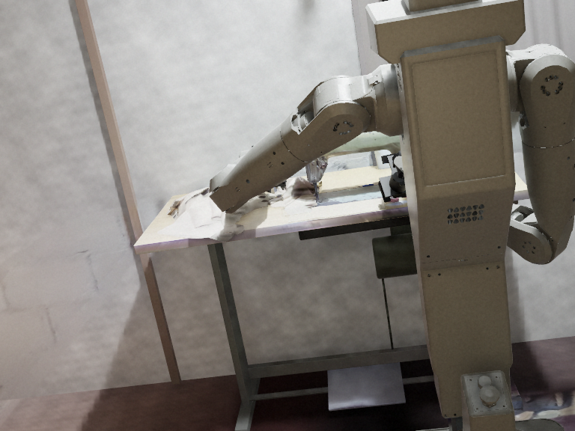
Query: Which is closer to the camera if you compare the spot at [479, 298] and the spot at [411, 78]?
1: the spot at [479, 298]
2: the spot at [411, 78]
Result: 2
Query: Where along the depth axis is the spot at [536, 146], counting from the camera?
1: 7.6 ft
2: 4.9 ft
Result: 2
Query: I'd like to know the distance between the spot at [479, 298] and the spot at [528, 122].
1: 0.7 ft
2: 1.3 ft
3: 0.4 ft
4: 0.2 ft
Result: 2
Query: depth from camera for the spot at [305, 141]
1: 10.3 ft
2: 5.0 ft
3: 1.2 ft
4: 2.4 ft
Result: 2
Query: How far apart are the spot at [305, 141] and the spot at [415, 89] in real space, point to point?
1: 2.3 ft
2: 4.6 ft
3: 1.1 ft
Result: 3
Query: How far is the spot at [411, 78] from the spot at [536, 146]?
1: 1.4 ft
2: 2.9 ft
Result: 1
